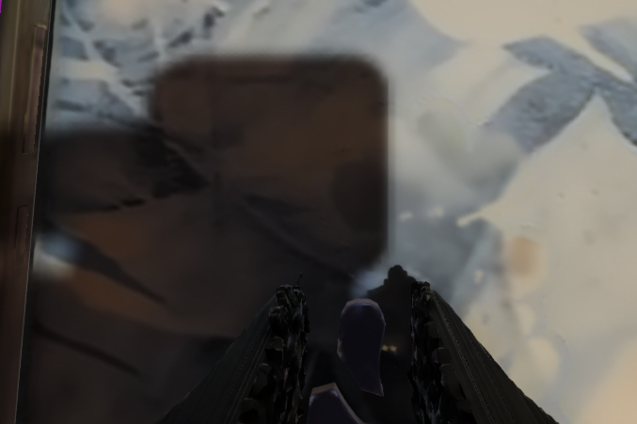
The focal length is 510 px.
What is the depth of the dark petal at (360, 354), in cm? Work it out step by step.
True span ≈ 1.8 cm
Opposite edges: (359, 388), (362, 299)
Span in the image = √((362 − 359)² + (388 − 299)²) = 89 px
Distance = focal length × true span / span in the image = 510 × 1.8 / 89 = 10.3 cm
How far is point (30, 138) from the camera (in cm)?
9.7
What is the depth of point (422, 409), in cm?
8.2
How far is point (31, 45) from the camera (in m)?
0.094
